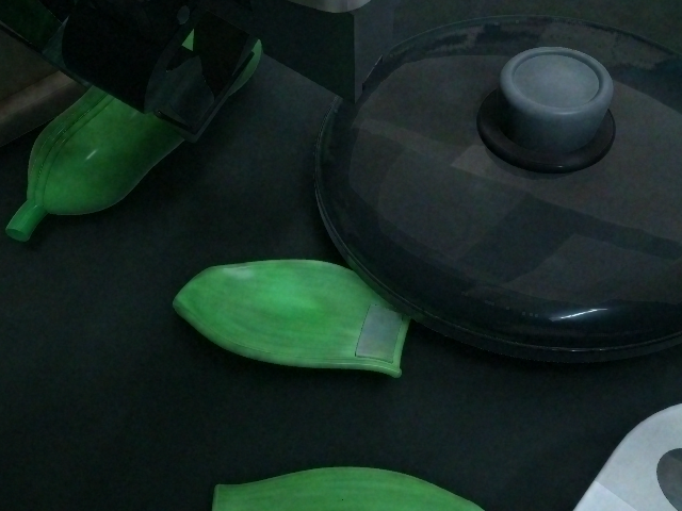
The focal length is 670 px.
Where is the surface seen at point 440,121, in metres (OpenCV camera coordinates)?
(0.025, -0.034, 0.170)

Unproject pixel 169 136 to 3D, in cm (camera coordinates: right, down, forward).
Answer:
(-4.7, -3.3, 18.4)

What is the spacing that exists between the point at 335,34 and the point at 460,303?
0.079m

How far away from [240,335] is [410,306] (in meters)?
0.039

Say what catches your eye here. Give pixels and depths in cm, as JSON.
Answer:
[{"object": "green vegetable", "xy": [366, 327], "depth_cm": 15.3}, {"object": "black round lid", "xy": [486, 234], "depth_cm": 14.8}]

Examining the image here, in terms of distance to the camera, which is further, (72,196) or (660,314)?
(72,196)

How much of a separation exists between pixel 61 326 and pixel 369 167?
88 mm

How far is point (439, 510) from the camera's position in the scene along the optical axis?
0.130 meters

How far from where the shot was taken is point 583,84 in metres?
0.153

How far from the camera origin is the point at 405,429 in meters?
0.146

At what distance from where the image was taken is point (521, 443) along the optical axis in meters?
0.142

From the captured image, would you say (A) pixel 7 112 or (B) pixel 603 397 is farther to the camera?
(A) pixel 7 112

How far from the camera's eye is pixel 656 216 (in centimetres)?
14.9

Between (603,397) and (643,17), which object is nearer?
(603,397)

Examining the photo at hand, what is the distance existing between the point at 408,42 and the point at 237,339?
0.336 feet

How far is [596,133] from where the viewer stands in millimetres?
161

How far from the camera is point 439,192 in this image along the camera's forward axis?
0.156 metres

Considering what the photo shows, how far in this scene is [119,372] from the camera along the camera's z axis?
0.161 meters
